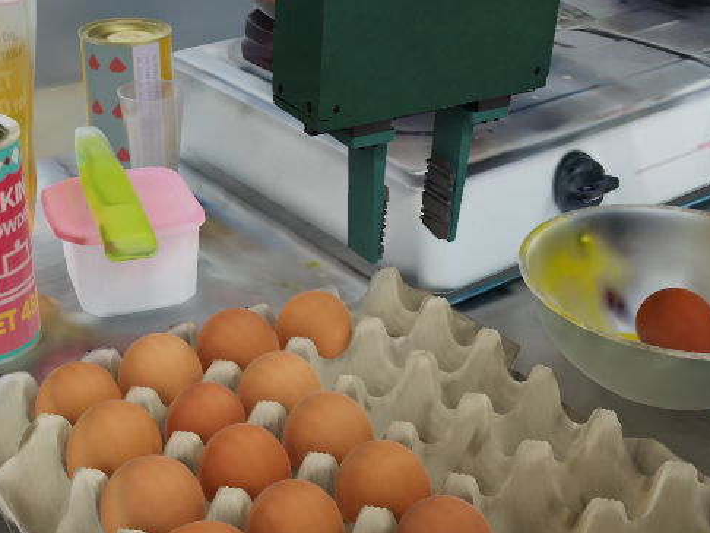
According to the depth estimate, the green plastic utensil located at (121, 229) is 66cm from the camera.
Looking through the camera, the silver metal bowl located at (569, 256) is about 71cm away.
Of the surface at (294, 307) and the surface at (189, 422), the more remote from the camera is the surface at (294, 307).
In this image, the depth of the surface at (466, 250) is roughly 73cm.
